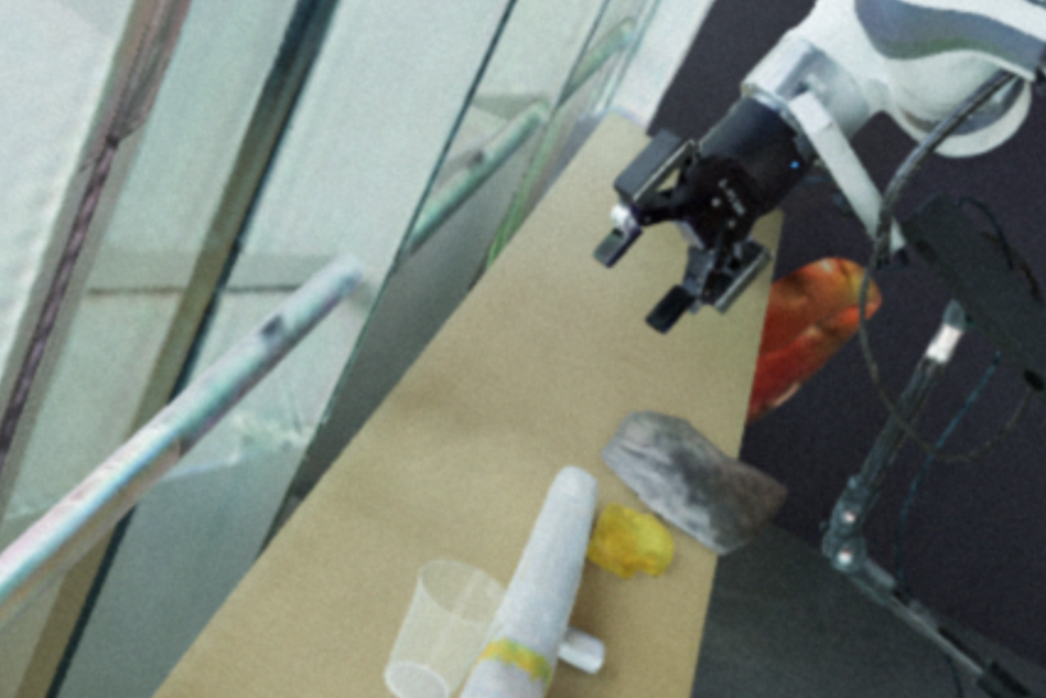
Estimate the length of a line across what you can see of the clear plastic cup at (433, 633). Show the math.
Actual size ≈ 7.9 cm
Endpoints: (402, 622), (484, 651)
Apparent size = sqrt((484 - 402)^2 + (651 - 622)^2) = 87 px
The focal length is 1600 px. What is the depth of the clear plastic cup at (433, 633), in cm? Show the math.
Distance = focal length * actual size / apparent size = 1600 * 7.9 / 87 = 145.3 cm
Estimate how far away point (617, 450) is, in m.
2.125
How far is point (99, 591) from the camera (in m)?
2.001
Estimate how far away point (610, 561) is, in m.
1.867
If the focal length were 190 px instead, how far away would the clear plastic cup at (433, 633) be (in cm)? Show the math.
Distance = focal length * actual size / apparent size = 190 * 7.9 / 87 = 17.3 cm
